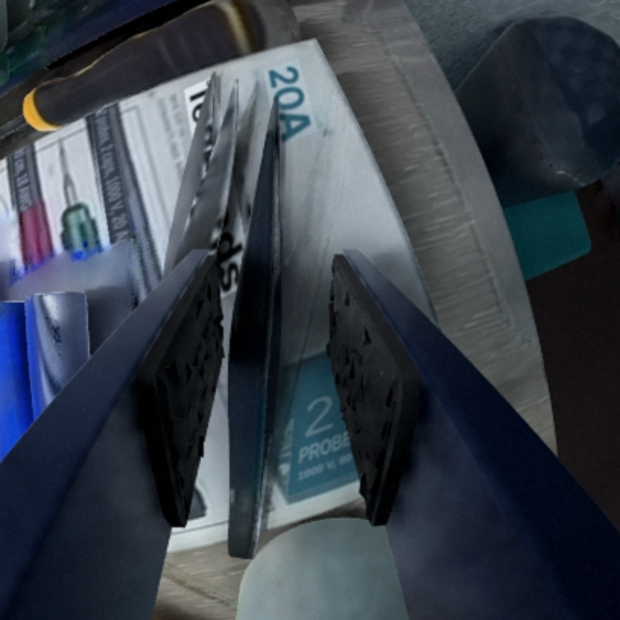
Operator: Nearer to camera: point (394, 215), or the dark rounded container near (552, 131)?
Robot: Point (394, 215)
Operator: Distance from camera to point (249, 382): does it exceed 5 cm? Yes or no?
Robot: Yes
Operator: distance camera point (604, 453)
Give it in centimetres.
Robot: About 95.9 cm
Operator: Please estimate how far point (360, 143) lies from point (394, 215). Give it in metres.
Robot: About 0.022 m
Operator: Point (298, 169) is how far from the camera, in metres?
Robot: About 0.104 m
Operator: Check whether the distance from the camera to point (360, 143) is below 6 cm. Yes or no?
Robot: No
